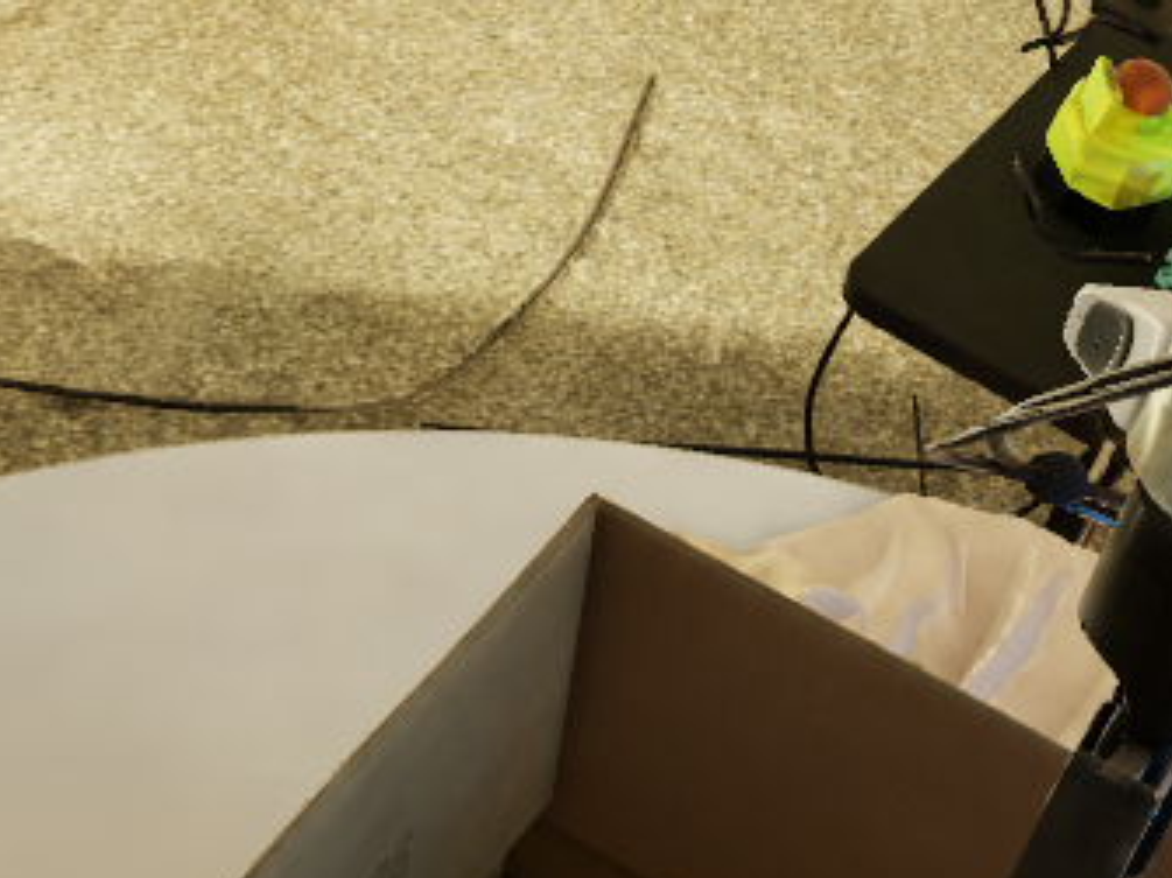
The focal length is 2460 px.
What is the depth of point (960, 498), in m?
2.445
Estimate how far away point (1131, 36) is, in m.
1.687
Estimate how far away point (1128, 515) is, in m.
0.699
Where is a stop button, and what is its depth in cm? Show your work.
Position in the image: (1142, 134)
Edge pixels: (1078, 227), (1158, 66)
Size in pixels = sqrt((1158 - 1078)^2 + (227 - 66)^2) = 180 px
Real size ≈ 10.7 cm
Depth = focal length * real size / size in pixels = 2460 * 10.7 / 180 = 146.2 cm
